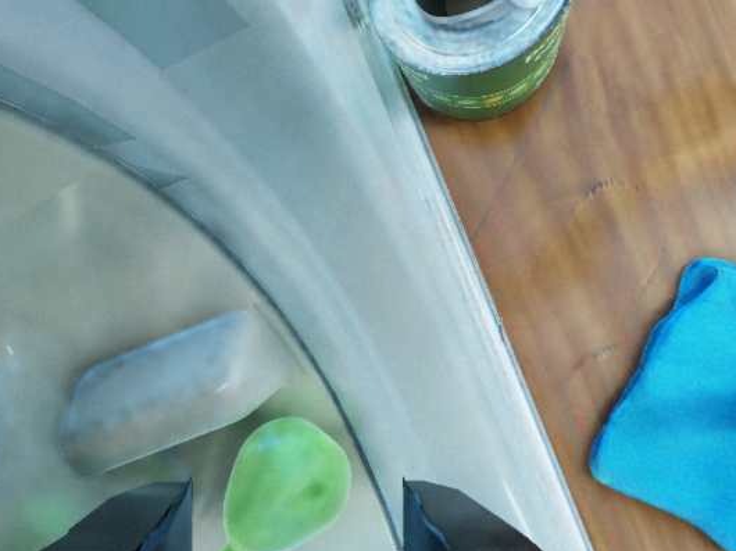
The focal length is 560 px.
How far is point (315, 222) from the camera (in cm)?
15.8
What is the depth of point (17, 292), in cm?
15.0
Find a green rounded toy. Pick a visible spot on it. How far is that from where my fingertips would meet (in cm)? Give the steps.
Where the fingertips would meet: at (298, 529), depth ~ 13.1 cm
Green rounded toy: at (313, 473), depth ~ 15.1 cm
Forward = object depth - fingertip depth = 15.1 - 13.1 = 2.0 cm
Right of the fingertips ~ 0.4 cm
Down from the fingertips ~ -0.7 cm
Straight-line distance = sqrt(forward**2 + right**2 + down**2) = sqrt(2.0**2 + 0.4**2 + (-0.7)**2) = 2.2 cm
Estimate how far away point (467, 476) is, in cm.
18.5
